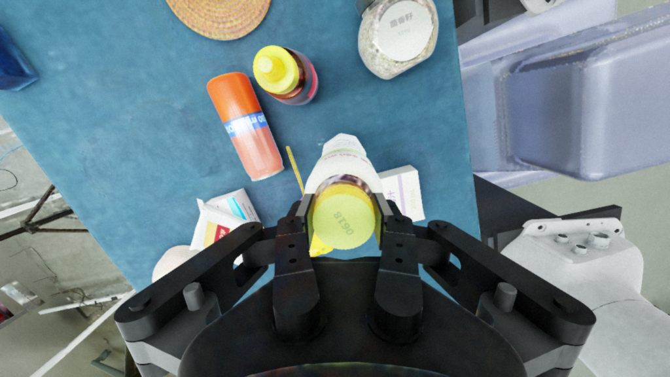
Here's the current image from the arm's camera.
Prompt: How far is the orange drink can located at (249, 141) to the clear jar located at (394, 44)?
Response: approximately 21.8cm

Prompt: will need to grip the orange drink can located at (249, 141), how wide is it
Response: approximately 5.6cm

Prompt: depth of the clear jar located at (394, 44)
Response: approximately 25.8cm

